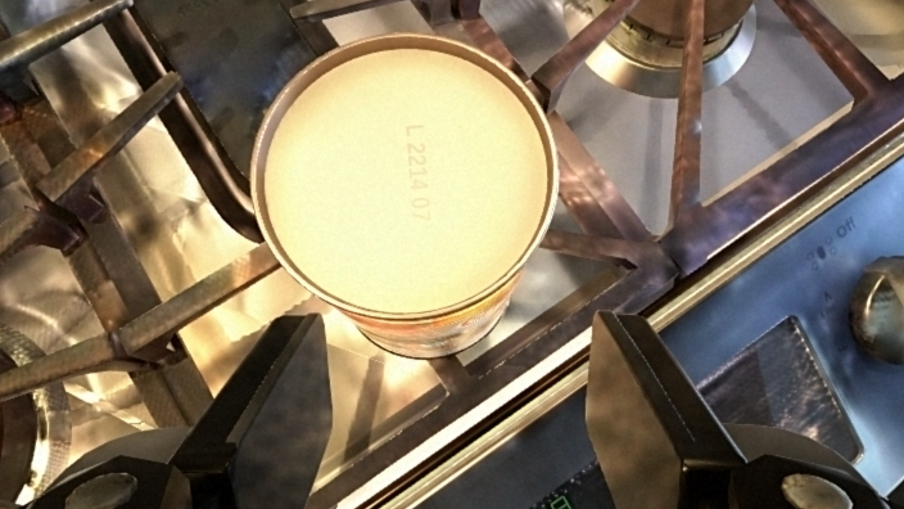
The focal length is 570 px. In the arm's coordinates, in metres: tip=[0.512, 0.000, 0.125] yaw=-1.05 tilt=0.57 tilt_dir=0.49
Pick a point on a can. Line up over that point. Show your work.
Can: at (456, 163)
Going straight down, the gripper lands at: (456, 392)
Gap right in the picture ≈ -0.001 m
Gap up in the picture ≈ 0.052 m
Picture right, in the arm's axes = (cos(yaw), sin(yaw)) = (cos(-1.05), sin(-1.05)) = (0.498, -0.867)
Picture up, in the arm's axes = (-sin(yaw), cos(yaw)) = (0.867, 0.498)
Move = gap right × picture right + gap up × picture up = -0.001 × (0.498, -0.867) + 0.052 × (0.867, 0.498) = (0.045, 0.027) m
New position = tip + move = (0.512, 0.000) + (0.045, 0.027) = (0.557, 0.027) m
Length of the move = √(0.045² + 0.027²) = 0.052 m
Lined up before moving (within 0.02 m)? 0.052 ≥ 0.02, so no
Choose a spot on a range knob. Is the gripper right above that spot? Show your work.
Range knob: at (902, 297)
Going straight down, the gripper lands at: (456, 392)
Gap right in the picture ≈ 0.199 m
Gap up in the picture ≈ 0.043 m
Picture right, in the arm's axes = (cos(yaw), sin(yaw)) = (cos(-1.05), sin(-1.05)) = (0.498, -0.867)
Picture up, in the arm's axes = (-sin(yaw), cos(yaw)) = (0.867, 0.498)
Move = gap right × picture right + gap up × picture up = 0.199 × (0.498, -0.867) + 0.043 × (0.867, 0.498) = (0.136, -0.151) m
New position = tip + move = (0.512, 0.000) + (0.136, -0.151) = (0.648, -0.151) m
Length of the move = √(0.136² + (-0.151)²) = 0.203 m
Lined up (within 0.02 m)? 0.203 ≥ 0.02, so no
